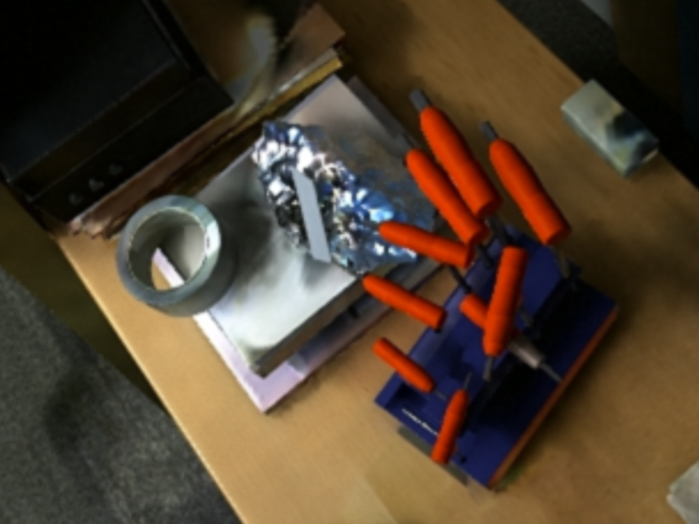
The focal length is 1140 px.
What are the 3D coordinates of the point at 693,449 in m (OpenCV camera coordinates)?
(0.281, 0.153, 0.961)

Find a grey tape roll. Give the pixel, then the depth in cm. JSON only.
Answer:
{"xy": [221, 256], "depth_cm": 100.9}

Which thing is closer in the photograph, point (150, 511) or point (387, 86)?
point (387, 86)

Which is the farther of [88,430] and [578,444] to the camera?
[88,430]

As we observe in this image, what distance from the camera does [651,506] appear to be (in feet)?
3.138

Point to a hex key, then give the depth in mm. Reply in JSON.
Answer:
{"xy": [463, 217], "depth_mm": 837}

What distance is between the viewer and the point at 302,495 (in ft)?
3.419

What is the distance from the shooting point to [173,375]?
1.114 metres

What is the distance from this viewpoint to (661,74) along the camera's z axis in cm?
194.1

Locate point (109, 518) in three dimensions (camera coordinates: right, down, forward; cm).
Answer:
(-44.7, 47.7, 210.6)

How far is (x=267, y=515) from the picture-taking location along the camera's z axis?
104.6 cm

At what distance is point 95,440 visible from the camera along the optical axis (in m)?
2.161

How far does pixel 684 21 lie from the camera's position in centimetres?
163.2

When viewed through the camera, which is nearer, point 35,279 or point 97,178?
point 97,178

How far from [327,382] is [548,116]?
32.5 centimetres

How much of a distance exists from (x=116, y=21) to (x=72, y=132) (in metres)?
0.111

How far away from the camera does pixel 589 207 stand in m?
1.045

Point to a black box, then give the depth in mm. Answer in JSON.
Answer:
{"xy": [93, 70], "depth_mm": 1012}

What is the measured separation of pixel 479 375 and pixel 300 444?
7.95 inches

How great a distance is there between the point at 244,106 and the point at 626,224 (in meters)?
0.368
